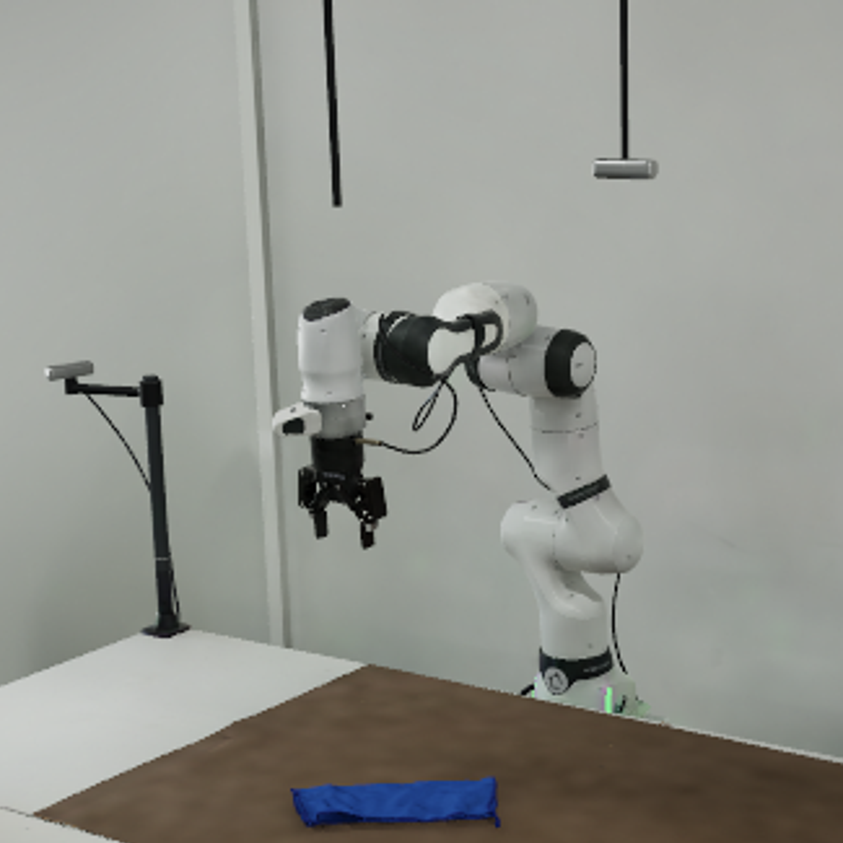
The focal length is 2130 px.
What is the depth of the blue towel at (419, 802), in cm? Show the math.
Actual size ≈ 29.1 cm
Edges: (293, 802), (497, 802)
Apparent size = 497 − 293 = 204 px
Depth = focal length × actual size / apparent size = 2130 × 29.1 / 204 = 303.8 cm
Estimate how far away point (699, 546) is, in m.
3.873
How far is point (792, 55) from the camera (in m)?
3.516
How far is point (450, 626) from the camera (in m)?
4.284
